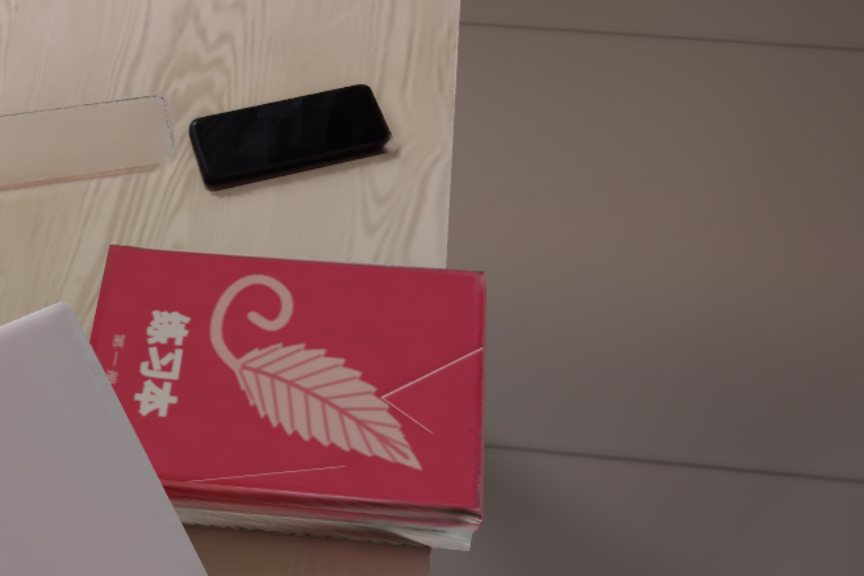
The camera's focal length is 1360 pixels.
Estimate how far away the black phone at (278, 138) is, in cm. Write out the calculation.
True size ≈ 17.2 cm
Edges: (194, 157), (383, 115)
Apparent size = √((383 - 194)² + (157 - 115)²) = 194 px
Depth = focal length · true size / apparent size = 1360 · 17.2 / 194 = 120.6 cm
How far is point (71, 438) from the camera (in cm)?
64.6
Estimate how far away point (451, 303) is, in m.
1.028
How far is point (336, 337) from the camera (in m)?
1.013
